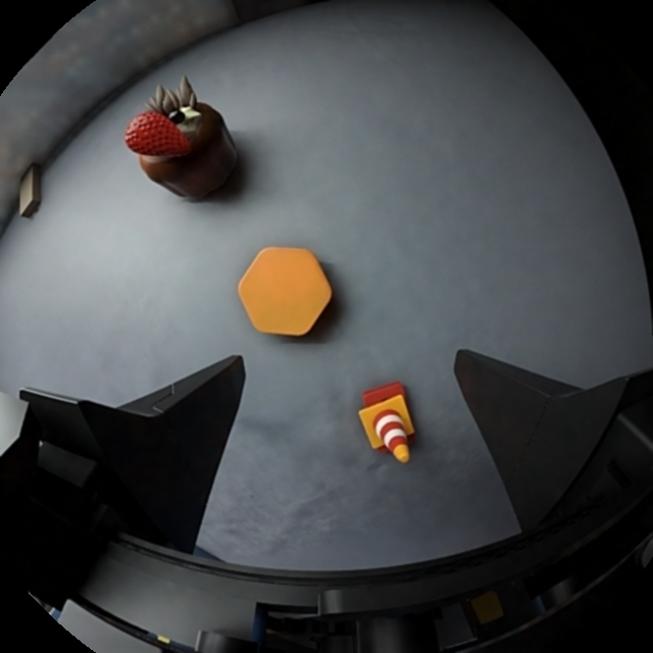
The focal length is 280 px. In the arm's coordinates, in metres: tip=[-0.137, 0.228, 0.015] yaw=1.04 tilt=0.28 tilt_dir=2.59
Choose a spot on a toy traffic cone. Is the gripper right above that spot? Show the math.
Toy traffic cone: at (382, 415)
Going straight down, the gripper lands at: (343, 344)
Offset right in the image ≈ 0.021 m
Offset up in the image ≈ -0.041 m
Image right, in the arm's axes = (cos(yaw), sin(yaw)) = (cos(1.04), sin(1.04)) = (0.506, 0.862)
Image up, in the arm's axes = (-sin(yaw), cos(yaw)) = (-0.862, 0.506)
Move = offset right × image right + offset up × image up = 0.021 × (0.506, 0.862) + (-0.041) × (-0.862, 0.506) = (0.046, -0.003) m
New position = tip + move = (-0.137, 0.228) + (0.046, -0.003) = (-0.091, 0.225) m
Distance to move = √(0.046² + (-0.003)²) = 0.046 m
Lined up (within 0.02 m)? 0.046 ≥ 0.02, so no
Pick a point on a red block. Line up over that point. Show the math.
Red block: at (387, 390)
Going straight down, the gripper lands at: (343, 344)
Offset right in the image ≈ 0.025 m
Offset up in the image ≈ -0.028 m
Image right, in the arm's axes = (cos(yaw), sin(yaw)) = (cos(1.04), sin(1.04)) = (0.506, 0.862)
Image up, in the arm's axes = (-sin(yaw), cos(yaw)) = (-0.862, 0.506)
Move = offset right × image right + offset up × image up = 0.025 × (0.506, 0.862) + (-0.028) × (-0.862, 0.506) = (0.037, 0.007) m
New position = tip + move = (-0.137, 0.228) + (0.037, 0.007) = (-0.100, 0.235) m
Distance to move = √(0.037² + 0.007²) = 0.038 m
Lined up to begin with (within 0.02 m)? 0.038 ≥ 0.02, so no
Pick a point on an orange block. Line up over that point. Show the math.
Orange block: at (271, 304)
Going straight down, the gripper lands at: (343, 344)
Offset right in the image ≈ -0.040 m
Offset up in the image ≈ 0.024 m
Image right, in the arm's axes = (cos(yaw), sin(yaw)) = (cos(1.04), sin(1.04)) = (0.506, 0.862)
Image up, in the arm's axes = (-sin(yaw), cos(yaw)) = (-0.862, 0.506)
Move = offset right × image right + offset up × image up = -0.040 × (0.506, 0.862) + 0.024 × (-0.862, 0.506) = (-0.041, -0.022) m
New position = tip + move = (-0.137, 0.228) + (-0.041, -0.022) = (-0.178, 0.206) m
Distance to move = √((-0.041)² + (-0.022)²) = 0.047 m
Lined up to begin with (within 0.02 m)? 0.047 ≥ 0.02, so no
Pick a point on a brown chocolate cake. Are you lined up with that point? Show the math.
Brown chocolate cake: at (178, 152)
Going straight down, the gripper lands at: (343, 344)
Offset right in the image ≈ -0.081 m
Offset up in the image ≈ 0.103 m
Image right, in the arm's axes = (cos(yaw), sin(yaw)) = (cos(1.04), sin(1.04)) = (0.506, 0.862)
Image up, in the arm's axes = (-sin(yaw), cos(yaw)) = (-0.862, 0.506)
Move = offset right × image right + offset up × image up = -0.081 × (0.506, 0.862) + 0.103 × (-0.862, 0.506) = (-0.130, -0.018) m
New position = tip + move = (-0.137, 0.228) + (-0.130, -0.018) = (-0.267, 0.210) m
Distance to move = √((-0.130)² + (-0.018)²) = 0.131 m
Lined up (within 0.02 m)? 0.131 ≥ 0.02, so no
